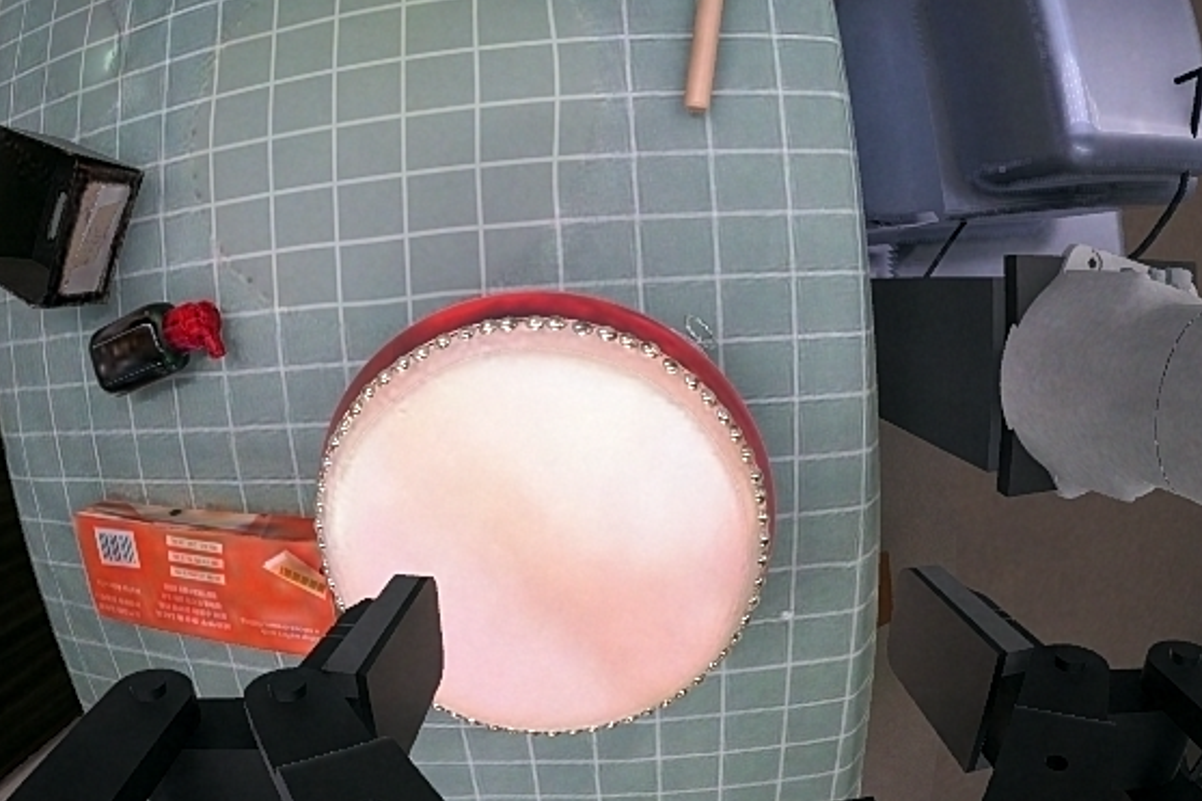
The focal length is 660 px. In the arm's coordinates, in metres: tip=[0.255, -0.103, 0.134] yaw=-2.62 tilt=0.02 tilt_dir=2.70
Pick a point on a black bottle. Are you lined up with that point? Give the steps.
Black bottle: pixel (130, 342)
Spot straight below the gripper: (634, 431)
Offset right in the image ≈ -0.330 m
Offset up in the image ≈ 0.034 m
Image right, in the arm's axes = (cos(yaw), sin(yaw)) = (cos(-2.62), sin(-2.62)) = (-0.867, -0.498)
Image up, in the arm's axes = (-sin(yaw), cos(yaw)) = (0.498, -0.867)
Move = offset right × image right + offset up × image up = -0.330 × (-0.867, -0.498) + 0.034 × (0.498, -0.867) = (0.303, 0.135) m
Goal = tip + move = (0.255, -0.103) + (0.303, 0.135) = (0.558, 0.032) m
Length of the move = √(0.303² + 0.135²) = 0.332 m
Lined up (within 0.02 m)? 0.332 ≥ 0.02, so no
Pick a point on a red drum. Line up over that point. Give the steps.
Red drum: pixel (549, 584)
Spot straight below the gripper: (634, 431)
Offset right in the image ≈ -0.039 m
Offset up in the image ≈ -0.071 m
Image right, in the arm's axes = (cos(yaw), sin(yaw)) = (cos(-2.62), sin(-2.62)) = (-0.867, -0.498)
Image up, in the arm's axes = (-sin(yaw), cos(yaw)) = (0.498, -0.867)
Move = offset right × image right + offset up × image up = -0.039 × (-0.867, -0.498) + (-0.071) × (0.498, -0.867) = (-0.002, 0.081) m
Goal = tip + move = (0.255, -0.103) + (-0.002, 0.081) = (0.253, -0.022) m
Length of the move = √((-0.002)² + 0.081²) = 0.081 m
Lined up before moving (within 0.02 m)? 0.081 ≥ 0.02, so no
